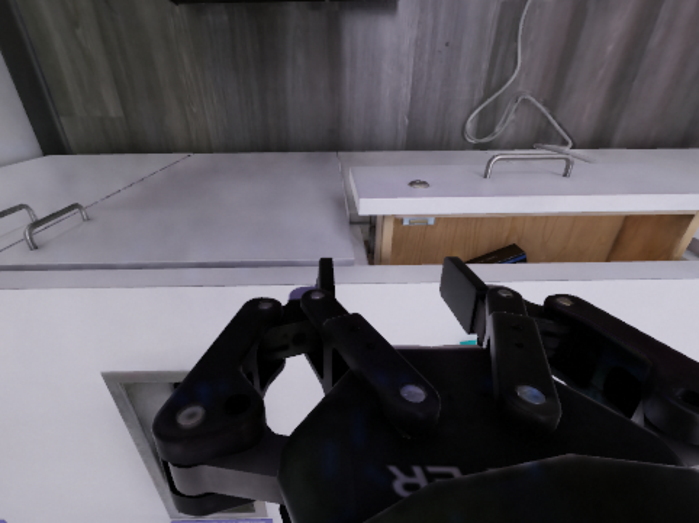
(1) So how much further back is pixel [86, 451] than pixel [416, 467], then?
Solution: 37.3 centimetres behind.
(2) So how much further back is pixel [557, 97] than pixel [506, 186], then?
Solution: 68.7 centimetres behind.
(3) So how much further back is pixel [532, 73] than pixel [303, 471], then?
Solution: 97.8 centimetres behind.
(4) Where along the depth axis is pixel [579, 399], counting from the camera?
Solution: It's about 8.1 centimetres away.
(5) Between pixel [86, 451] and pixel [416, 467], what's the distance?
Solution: About 58.5 centimetres.
